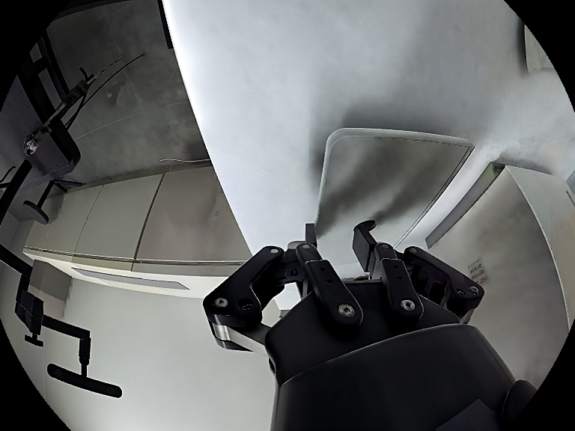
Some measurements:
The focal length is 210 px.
- line length the shallow rectangular tray at pixel (425,136) to the spot at pixel (297,259) (cm): 10
- the spot at pixel (436,174) z-depth (cm): 11
- nearer to lens (the spot at pixel (198,177) / the spot at pixel (297,259)): spot at pixel (297,259)
- real distance the spot at pixel (411,84) to the spot at pixel (317,30) (cm): 6
- the shallow rectangular tray at pixel (425,136) depth estimate (cm): 9
- camera-nearest of the spot at pixel (198,164) and the spot at pixel (501,289): spot at pixel (501,289)
